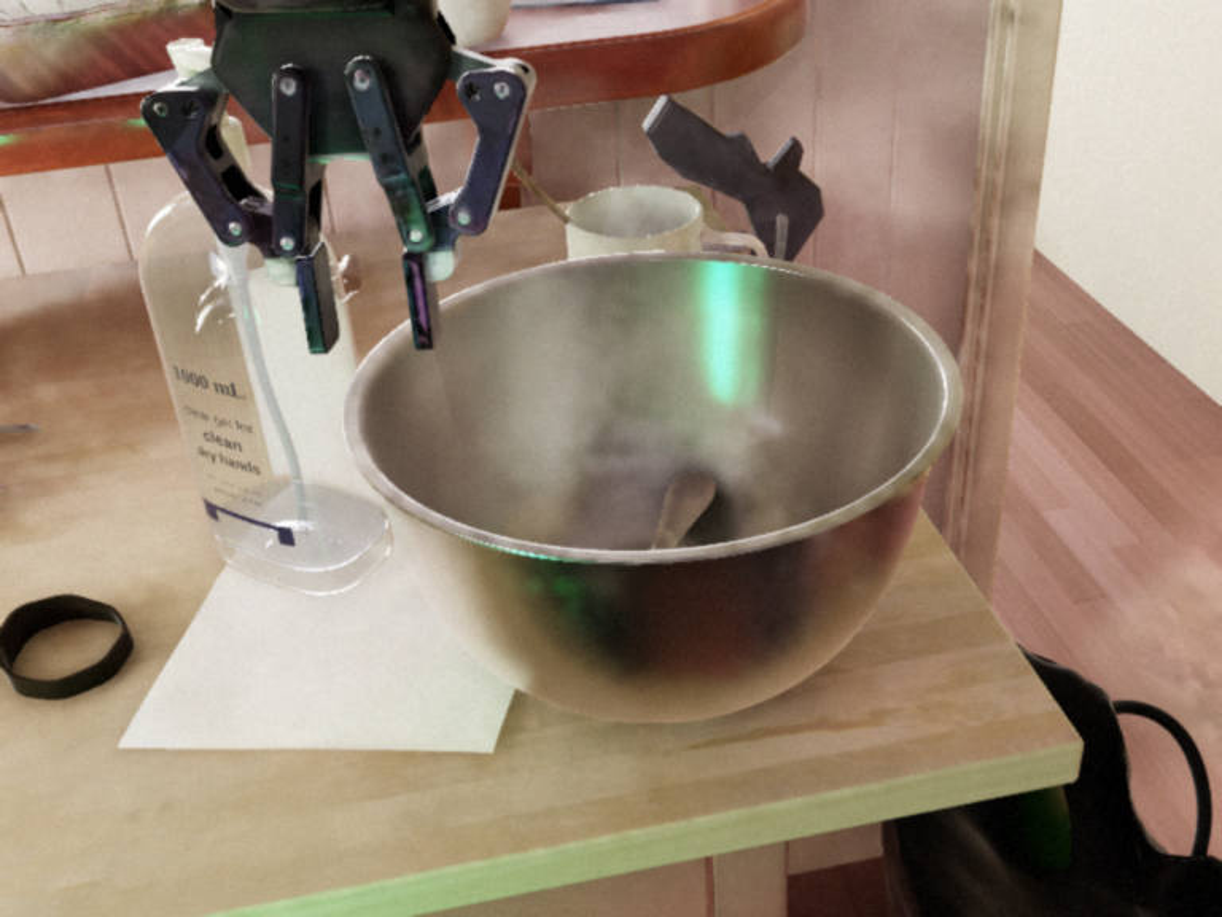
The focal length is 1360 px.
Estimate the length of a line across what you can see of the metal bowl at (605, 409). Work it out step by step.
True size ≈ 20.9 cm
Edges: (372, 487), (924, 487)
Size in the image = 924 − 372 = 552 px
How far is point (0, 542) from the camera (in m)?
0.737
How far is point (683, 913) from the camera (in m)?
0.624
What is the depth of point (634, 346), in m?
0.696
